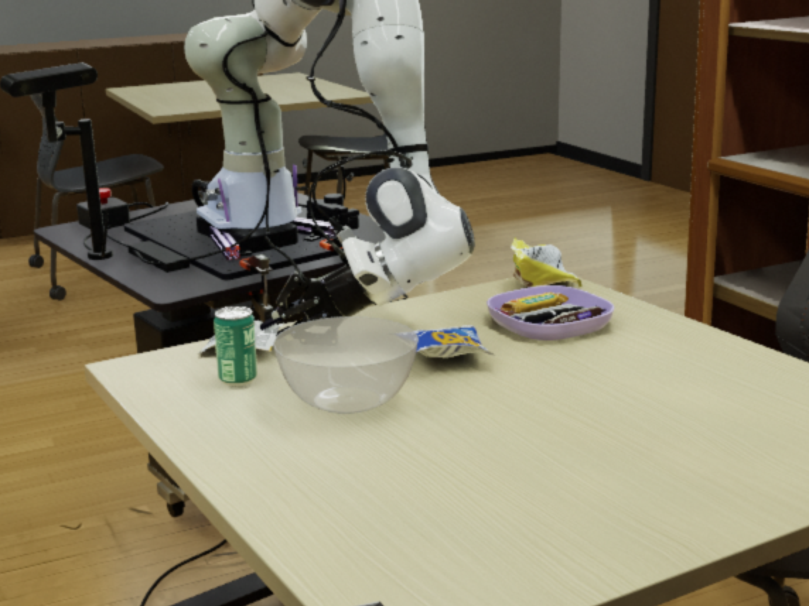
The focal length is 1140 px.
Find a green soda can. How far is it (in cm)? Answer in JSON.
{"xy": [232, 329], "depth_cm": 162.3}
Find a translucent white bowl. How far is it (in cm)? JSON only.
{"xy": [320, 359], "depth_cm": 165.4}
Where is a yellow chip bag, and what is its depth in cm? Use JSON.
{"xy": [528, 269], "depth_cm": 199.5}
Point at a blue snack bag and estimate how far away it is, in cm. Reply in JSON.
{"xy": [457, 338], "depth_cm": 168.9}
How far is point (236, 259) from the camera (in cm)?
212.0
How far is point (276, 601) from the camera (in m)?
2.403
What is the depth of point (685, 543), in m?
1.203
